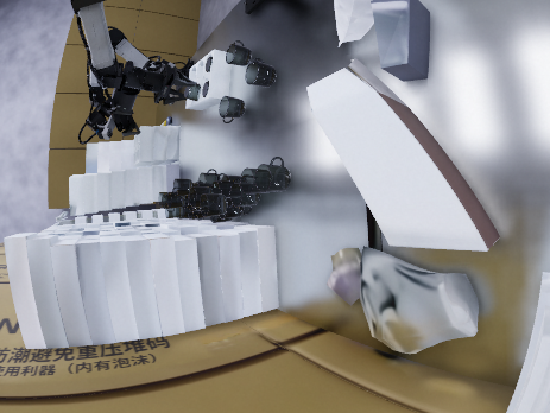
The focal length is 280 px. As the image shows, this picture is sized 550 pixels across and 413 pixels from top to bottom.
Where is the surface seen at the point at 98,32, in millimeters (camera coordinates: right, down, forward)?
(-411, -400, 468)

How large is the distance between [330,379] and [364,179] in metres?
0.25

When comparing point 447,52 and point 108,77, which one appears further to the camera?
point 108,77

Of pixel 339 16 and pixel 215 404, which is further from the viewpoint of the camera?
pixel 339 16

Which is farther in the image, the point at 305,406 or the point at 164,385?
the point at 164,385

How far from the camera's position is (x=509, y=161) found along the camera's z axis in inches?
8.79

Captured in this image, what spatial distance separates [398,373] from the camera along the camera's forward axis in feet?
0.98

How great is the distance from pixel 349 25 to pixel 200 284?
1.587ft

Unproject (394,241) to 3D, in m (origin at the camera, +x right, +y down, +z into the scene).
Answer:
(0.121, 0.036, 0.264)

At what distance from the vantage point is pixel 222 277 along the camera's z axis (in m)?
0.51

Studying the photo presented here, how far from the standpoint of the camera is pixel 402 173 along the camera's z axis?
0.836ft

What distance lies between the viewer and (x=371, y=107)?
278 millimetres

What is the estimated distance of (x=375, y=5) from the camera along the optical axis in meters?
0.27

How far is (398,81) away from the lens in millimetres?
329

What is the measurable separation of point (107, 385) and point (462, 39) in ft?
2.02

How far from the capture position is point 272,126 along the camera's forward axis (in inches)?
22.34

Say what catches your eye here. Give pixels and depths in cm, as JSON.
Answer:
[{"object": "brown carton", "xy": [101, 370], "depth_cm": 29.0}, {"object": "small packet", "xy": [349, 268], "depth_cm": 41.1}, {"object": "white box", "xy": [416, 214], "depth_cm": 24.4}, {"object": "white rectangular block", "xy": [204, 265], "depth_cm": 48.9}]

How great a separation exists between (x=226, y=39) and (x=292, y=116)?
0.45m
